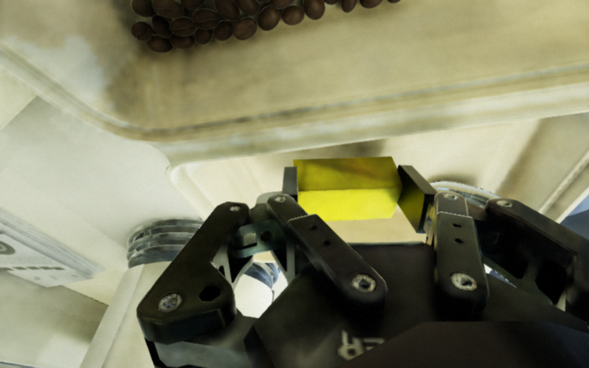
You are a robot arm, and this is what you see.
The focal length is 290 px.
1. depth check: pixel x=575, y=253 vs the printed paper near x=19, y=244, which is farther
the printed paper near x=19, y=244
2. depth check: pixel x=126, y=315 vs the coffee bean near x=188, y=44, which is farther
pixel x=126, y=315
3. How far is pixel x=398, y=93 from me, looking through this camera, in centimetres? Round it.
~11 centimetres
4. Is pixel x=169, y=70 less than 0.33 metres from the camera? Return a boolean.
true
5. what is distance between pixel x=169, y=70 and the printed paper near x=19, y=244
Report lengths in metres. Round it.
~0.32 metres
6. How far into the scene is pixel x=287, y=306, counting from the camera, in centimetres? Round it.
~8 centimetres
